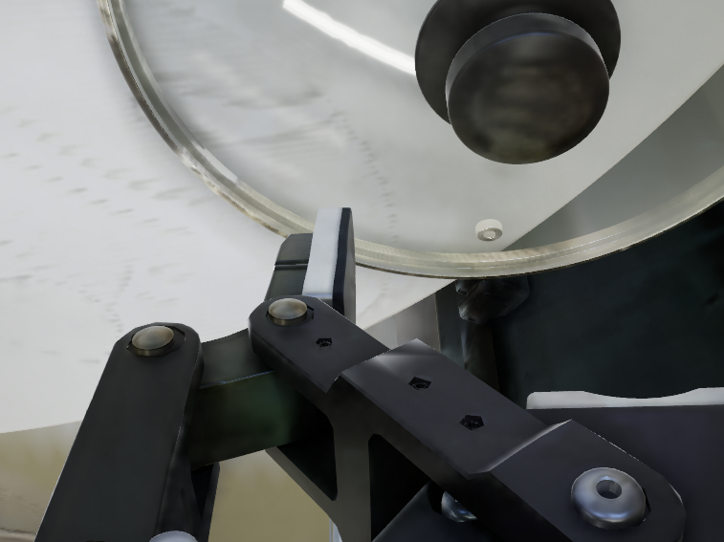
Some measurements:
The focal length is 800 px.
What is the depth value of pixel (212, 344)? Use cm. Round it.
It's about 12 cm away.
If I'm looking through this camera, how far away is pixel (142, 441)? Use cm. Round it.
9 cm from the camera.
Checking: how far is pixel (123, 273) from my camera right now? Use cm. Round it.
The depth is 35 cm.
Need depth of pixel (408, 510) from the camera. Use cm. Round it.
It's 9 cm away.
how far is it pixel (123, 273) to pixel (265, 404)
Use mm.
It comes to 251 mm.
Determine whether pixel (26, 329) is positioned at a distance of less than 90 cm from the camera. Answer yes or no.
yes
